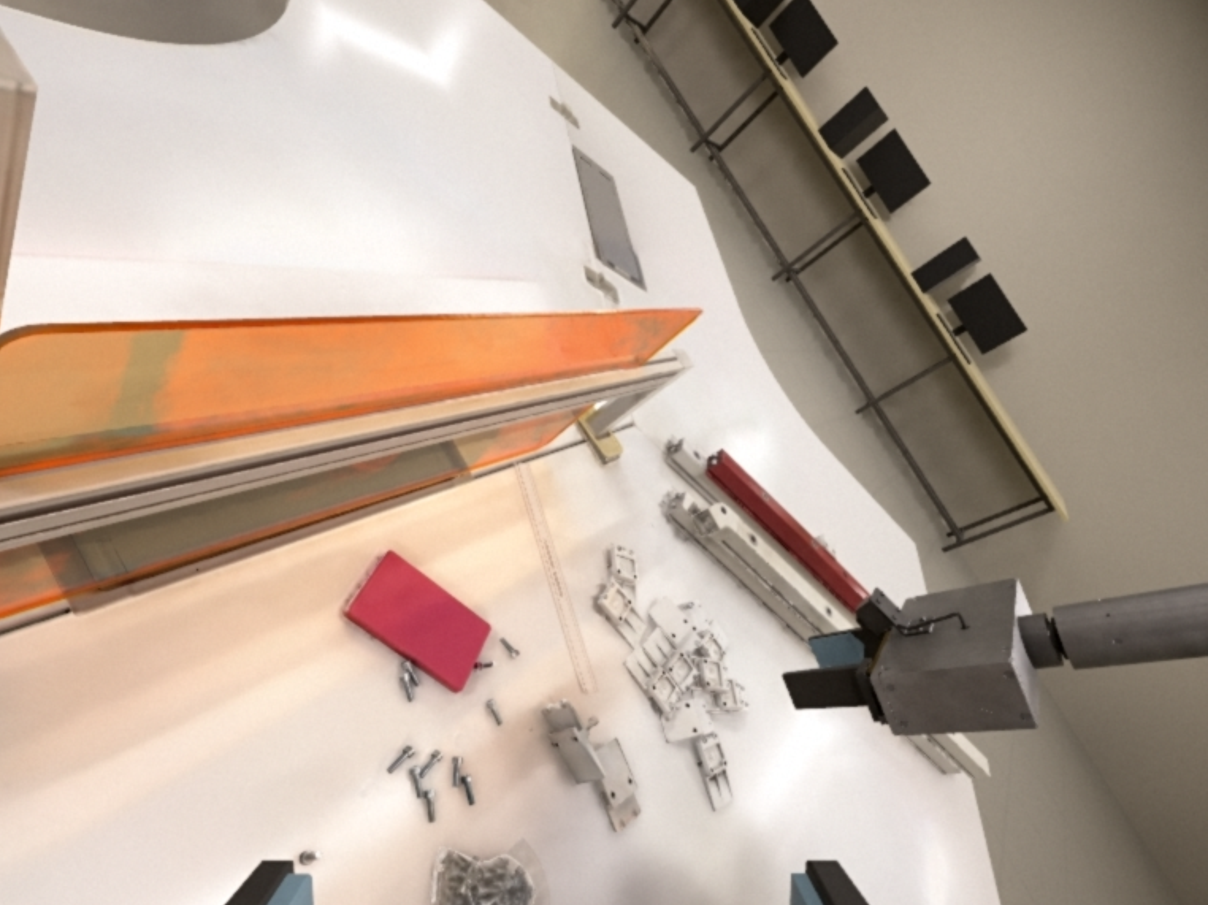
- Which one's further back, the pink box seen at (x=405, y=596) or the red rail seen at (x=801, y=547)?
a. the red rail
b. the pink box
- a
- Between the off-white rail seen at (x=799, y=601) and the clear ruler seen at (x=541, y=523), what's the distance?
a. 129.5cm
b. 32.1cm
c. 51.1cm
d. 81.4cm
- c
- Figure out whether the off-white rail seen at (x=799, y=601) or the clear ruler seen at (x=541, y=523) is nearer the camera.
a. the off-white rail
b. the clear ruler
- b
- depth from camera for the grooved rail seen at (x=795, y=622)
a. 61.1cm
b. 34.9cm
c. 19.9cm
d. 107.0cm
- d
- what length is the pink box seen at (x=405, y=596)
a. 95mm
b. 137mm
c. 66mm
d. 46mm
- b
